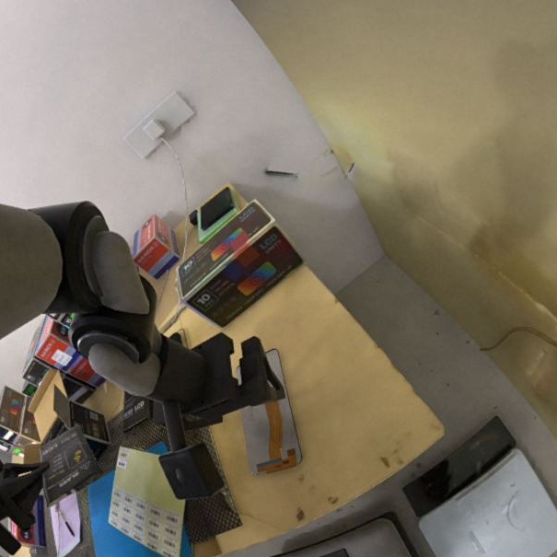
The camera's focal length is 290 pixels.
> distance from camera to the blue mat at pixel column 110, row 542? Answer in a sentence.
Looking through the camera, the blue mat at pixel column 110, row 542 is about 29.4cm away.
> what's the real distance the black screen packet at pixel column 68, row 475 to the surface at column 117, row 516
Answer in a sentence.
The distance separating the black screen packet at pixel column 68, row 475 and the surface at column 117, row 516 is roughly 22.0cm.
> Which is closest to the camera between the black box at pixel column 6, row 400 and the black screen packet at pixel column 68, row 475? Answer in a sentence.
From the camera's viewpoint, the closer of the black box at pixel column 6, row 400 and the black screen packet at pixel column 68, row 475 is the black screen packet.
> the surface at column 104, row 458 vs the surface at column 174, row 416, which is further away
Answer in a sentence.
Between the surface at column 104, row 458 and the surface at column 174, row 416, the object deeper in the scene is the surface at column 104, row 458.
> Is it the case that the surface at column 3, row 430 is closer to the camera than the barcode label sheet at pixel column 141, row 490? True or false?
False
